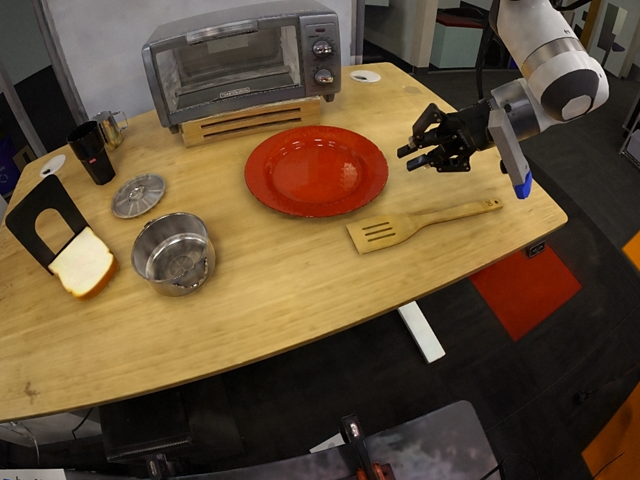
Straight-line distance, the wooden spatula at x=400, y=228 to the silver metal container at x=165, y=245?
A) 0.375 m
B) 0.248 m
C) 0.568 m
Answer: A
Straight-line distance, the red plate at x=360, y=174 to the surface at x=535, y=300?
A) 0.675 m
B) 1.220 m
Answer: B
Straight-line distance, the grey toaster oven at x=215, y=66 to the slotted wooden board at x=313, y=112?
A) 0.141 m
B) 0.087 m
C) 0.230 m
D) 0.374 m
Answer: C
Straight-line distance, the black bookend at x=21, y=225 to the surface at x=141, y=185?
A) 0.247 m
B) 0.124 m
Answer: A
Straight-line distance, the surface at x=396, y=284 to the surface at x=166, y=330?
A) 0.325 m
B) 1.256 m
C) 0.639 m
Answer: A
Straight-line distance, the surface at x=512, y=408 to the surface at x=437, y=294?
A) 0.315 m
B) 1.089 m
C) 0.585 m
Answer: C
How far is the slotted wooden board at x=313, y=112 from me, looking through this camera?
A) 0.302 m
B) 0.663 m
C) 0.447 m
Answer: B
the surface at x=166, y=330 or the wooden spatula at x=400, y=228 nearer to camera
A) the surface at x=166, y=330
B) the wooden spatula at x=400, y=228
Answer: A
